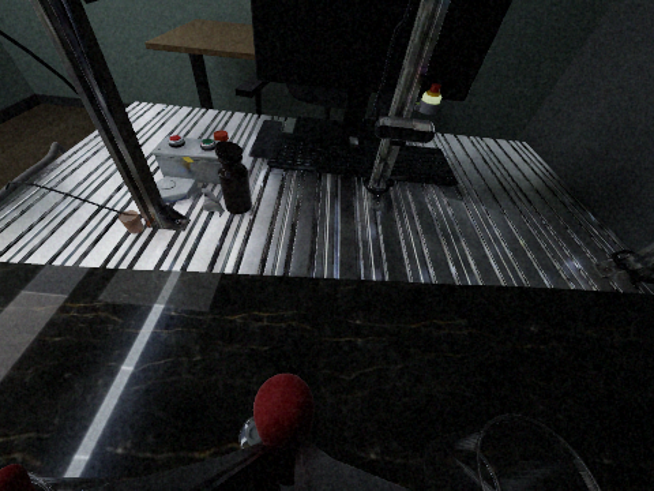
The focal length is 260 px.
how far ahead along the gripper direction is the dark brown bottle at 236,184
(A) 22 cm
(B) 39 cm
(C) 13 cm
(B) 39 cm
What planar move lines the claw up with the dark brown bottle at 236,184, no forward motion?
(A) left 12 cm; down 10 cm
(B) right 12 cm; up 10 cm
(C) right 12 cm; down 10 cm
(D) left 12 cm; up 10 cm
(D) left 12 cm; up 10 cm
